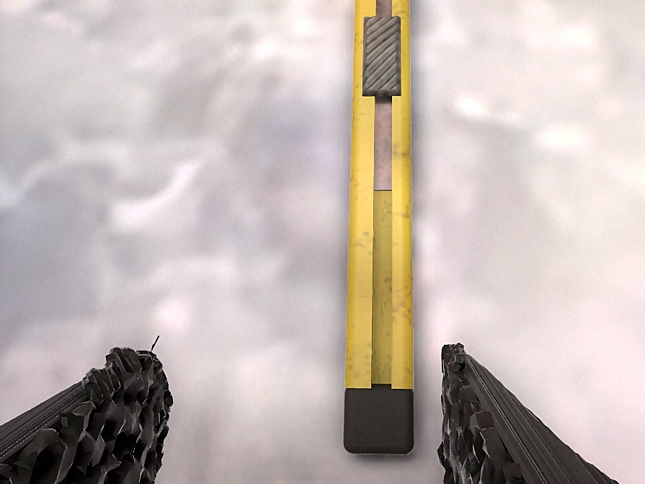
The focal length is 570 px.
<question>Along the approach direction, how far is the yellow utility knife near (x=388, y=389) past the fingertips (centimetres)?</question>
<answer>1.1</answer>
<question>camera to pixel (x=398, y=307) distance pls
Answer in centimetres.</question>
<answer>11.5</answer>
<question>To center the gripper on the yellow utility knife, go left or right?</question>
<answer>right</answer>
